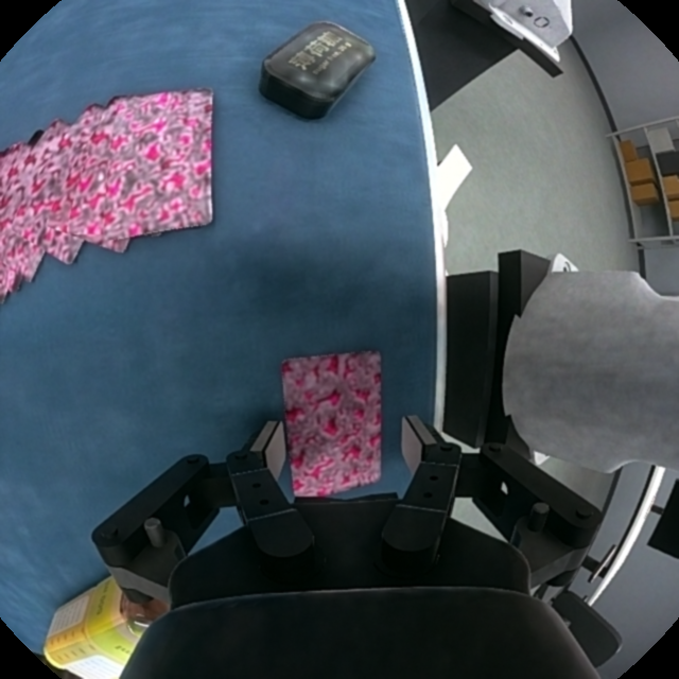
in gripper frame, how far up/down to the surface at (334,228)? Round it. The up/down move of the end effector in its own frame that lines it up with the surface at (334,228) is 0.11 m up.
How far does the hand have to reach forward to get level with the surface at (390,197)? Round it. Something like 0.03 m.
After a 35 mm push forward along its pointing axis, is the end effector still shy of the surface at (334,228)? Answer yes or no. No.
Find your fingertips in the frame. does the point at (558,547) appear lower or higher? The point at (558,547) is lower in the frame.
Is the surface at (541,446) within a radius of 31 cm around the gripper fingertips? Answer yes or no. Yes.
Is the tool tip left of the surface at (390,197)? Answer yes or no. Yes.
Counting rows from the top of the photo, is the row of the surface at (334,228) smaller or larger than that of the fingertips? The row number is smaller for the surface at (334,228).
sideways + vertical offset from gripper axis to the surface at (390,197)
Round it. Go 0.03 m to the right and 0.13 m up.
